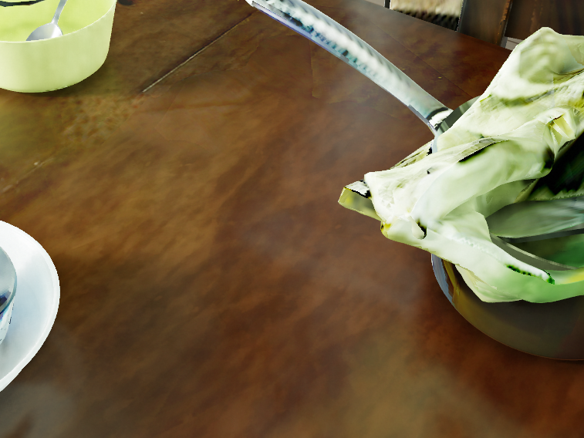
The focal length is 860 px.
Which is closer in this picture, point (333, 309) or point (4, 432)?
point (4, 432)

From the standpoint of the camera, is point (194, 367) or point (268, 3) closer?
point (194, 367)

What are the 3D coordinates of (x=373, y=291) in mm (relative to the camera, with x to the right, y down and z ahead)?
(46, 41, 485)

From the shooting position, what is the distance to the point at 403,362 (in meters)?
0.45

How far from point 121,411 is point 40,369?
50 millimetres

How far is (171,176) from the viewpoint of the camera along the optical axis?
55.3cm

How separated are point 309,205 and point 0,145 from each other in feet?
0.69

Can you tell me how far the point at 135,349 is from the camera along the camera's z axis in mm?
450

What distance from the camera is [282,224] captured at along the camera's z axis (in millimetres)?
523

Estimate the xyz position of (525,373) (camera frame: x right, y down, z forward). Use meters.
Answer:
(0.121, 0.080, 0.445)

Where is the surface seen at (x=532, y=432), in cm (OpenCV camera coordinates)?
(11.7, 10.4, 41.9)

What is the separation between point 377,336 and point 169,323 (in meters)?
0.11

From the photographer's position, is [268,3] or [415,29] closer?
[268,3]

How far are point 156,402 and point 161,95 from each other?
264mm

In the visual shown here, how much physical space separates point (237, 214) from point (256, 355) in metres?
0.11

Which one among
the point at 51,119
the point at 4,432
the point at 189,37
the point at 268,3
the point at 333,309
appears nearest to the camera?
the point at 4,432

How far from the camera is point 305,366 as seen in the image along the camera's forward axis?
445 mm

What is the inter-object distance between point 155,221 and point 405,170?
0.18 meters

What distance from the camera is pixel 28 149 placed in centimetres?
56.9

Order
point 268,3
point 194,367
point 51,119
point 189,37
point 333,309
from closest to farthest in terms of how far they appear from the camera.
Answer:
point 194,367 < point 333,309 < point 268,3 < point 51,119 < point 189,37

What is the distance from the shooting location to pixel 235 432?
0.41 meters

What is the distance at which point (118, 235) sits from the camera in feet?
1.68

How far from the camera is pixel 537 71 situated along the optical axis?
0.48m
